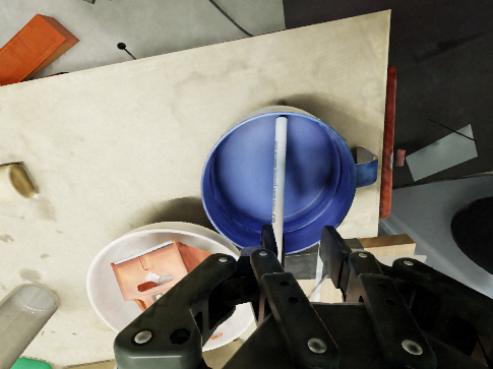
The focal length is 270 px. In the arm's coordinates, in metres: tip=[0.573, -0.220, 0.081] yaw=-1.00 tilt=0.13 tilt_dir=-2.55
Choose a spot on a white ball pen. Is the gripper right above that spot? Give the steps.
White ball pen: pixel (278, 195)
Spot straight below the gripper: (282, 192)
Gap right in the picture ≈ -0.009 m
Gap up in the picture ≈ 0.012 m
Picture right, in the arm's axes = (cos(yaw), sin(yaw)) = (cos(-1.00), sin(-1.00)) = (0.540, -0.841)
Picture up, in the arm's axes = (-sin(yaw), cos(yaw)) = (0.841, 0.540)
Move = gap right * picture right + gap up * picture up = -0.009 * (0.540, -0.841) + 0.012 * (0.841, 0.540) = (0.005, 0.014) m
Goal = tip + move = (0.573, -0.220) + (0.005, 0.014) = (0.578, -0.206) m
Distance to move = sqrt(0.005^2 + 0.014^2) = 0.015 m
Lined up (within 0.02 m)? 0.015 < 0.02, so yes
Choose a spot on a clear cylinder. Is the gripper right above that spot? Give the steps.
Clear cylinder: pixel (10, 340)
Spot straight below the gripper: (282, 192)
Gap right in the picture ≈ -0.231 m
Gap up in the picture ≈ -0.125 m
Picture right, in the arm's axes = (cos(yaw), sin(yaw)) = (cos(-1.00), sin(-1.00)) = (0.540, -0.841)
Picture up, in the arm's axes = (-sin(yaw), cos(yaw)) = (0.841, 0.540)
Move = gap right * picture right + gap up * picture up = -0.231 * (0.540, -0.841) + (-0.125) * (0.841, 0.540) = (-0.230, 0.127) m
Goal = tip + move = (0.573, -0.220) + (-0.230, 0.127) = (0.343, -0.093) m
Distance to move = sqrt((-0.230)^2 + 0.127^2) = 0.263 m
Lined up (within 0.02 m)? 0.263 >= 0.02, so no
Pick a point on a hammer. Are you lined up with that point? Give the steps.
Hammer: pixel (16, 184)
Spot straight below the gripper: (282, 192)
Gap right in the picture ≈ -0.213 m
Gap up in the picture ≈ 0.004 m
Picture right, in the arm's axes = (cos(yaw), sin(yaw)) = (cos(-1.00), sin(-1.00)) = (0.540, -0.841)
Picture up, in the arm's axes = (-sin(yaw), cos(yaw)) = (0.841, 0.540)
Move = gap right * picture right + gap up * picture up = -0.213 * (0.540, -0.841) + 0.004 * (0.841, 0.540) = (-0.112, 0.181) m
Goal = tip + move = (0.573, -0.220) + (-0.112, 0.181) = (0.461, -0.039) m
Distance to move = sqrt((-0.112)^2 + 0.181^2) = 0.213 m
Lined up (within 0.02 m)? 0.213 >= 0.02, so no
